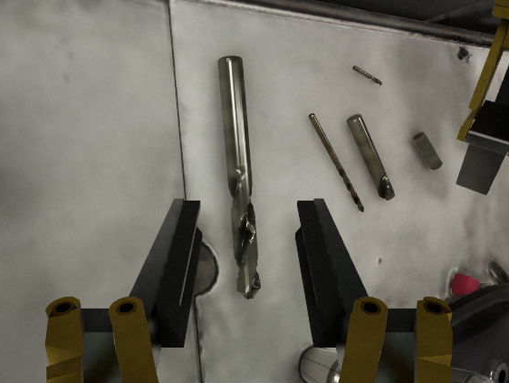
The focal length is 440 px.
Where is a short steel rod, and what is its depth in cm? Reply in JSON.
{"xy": [436, 162], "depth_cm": 36.4}
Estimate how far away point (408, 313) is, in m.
0.132
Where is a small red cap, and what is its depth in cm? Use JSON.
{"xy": [465, 284], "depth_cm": 38.9}
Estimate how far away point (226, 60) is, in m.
0.242
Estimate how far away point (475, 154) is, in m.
0.283
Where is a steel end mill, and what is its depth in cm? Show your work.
Location: (365, 140)
Edge pixels: (352, 115), (390, 200)
Size in pixels = sqrt((390 - 352)^2 + (200 - 115)^2) = 93 px
True size ≈ 7.1 cm
Depth = focal length * true size / size in pixels = 440 * 7.1 / 93 = 33.6 cm
